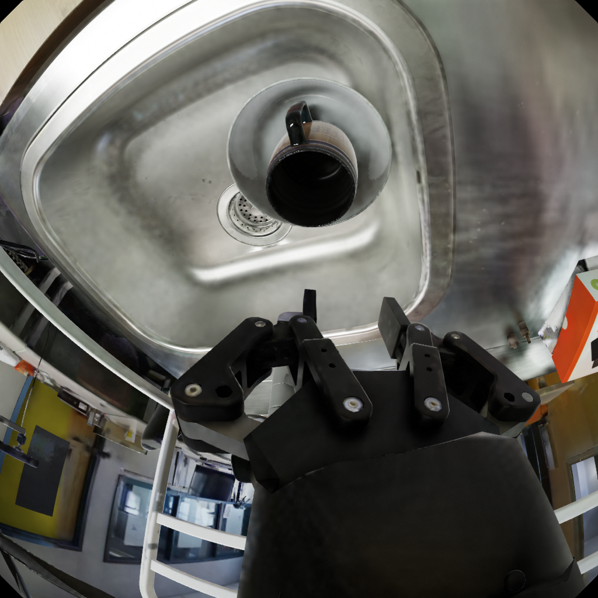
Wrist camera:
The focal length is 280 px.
[request] Where along the depth axis is the surface at (533, 298), counting from the camera? Write numbers in words.
[reply] twenty-eight centimetres
[request] Give me the depth of the surface at (97, 204). Write numbers in words.
[reply] thirty-two centimetres
[request] Say whether the surface at (314, 174) is located less than 61 centimetres from the camera that shot this. Return a boolean.
[reply] true
[request] I want the depth gap: how far behind the surface at (417, 40) is the surface at (108, 263)? Write numbers in words.
[reply] twenty-three centimetres
[request] What's the z-distance of the surface at (93, 154) from the camera? Write numbers in words.
[reply] twenty-eight centimetres
